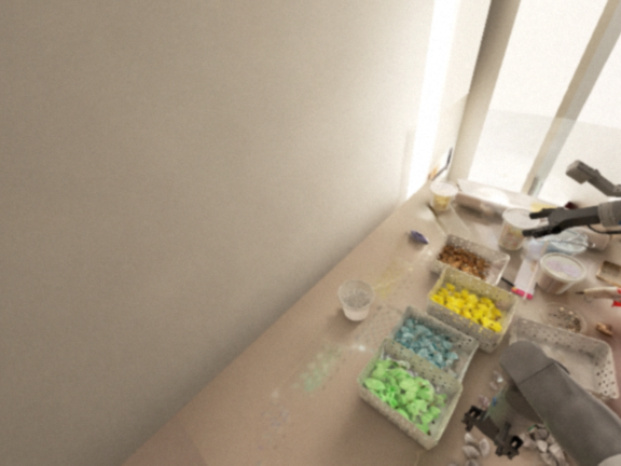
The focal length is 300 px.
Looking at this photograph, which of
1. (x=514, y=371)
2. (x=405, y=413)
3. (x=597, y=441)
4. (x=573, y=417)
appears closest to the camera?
(x=597, y=441)

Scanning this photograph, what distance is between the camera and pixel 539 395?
14.34 inches

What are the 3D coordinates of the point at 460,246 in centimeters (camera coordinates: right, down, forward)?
(50.0, 4.4, 97.8)

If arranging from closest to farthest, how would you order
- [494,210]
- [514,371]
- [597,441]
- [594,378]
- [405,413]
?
1. [597,441]
2. [514,371]
3. [405,413]
4. [594,378]
5. [494,210]

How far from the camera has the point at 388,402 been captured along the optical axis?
0.66 meters

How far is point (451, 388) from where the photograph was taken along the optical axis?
0.66 metres

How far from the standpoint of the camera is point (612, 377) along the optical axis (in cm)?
64.1

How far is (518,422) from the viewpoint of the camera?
45.0 centimetres

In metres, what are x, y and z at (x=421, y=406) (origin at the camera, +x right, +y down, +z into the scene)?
(0.243, 0.368, 0.640)

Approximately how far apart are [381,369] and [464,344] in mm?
227

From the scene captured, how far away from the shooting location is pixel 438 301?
2.698ft

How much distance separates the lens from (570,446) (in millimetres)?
316

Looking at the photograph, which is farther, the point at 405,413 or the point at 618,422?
the point at 405,413

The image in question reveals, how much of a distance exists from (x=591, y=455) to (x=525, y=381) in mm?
97

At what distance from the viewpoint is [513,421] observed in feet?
1.49

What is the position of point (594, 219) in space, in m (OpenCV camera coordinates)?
(0.654, -0.030, 0.687)

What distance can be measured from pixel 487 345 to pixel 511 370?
0.38 metres

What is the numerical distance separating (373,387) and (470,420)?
193mm

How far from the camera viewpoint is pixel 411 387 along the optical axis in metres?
0.67

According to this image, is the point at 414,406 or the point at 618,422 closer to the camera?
the point at 618,422

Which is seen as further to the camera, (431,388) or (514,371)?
(431,388)

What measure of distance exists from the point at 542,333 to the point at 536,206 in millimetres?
569

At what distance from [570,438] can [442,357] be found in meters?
0.45
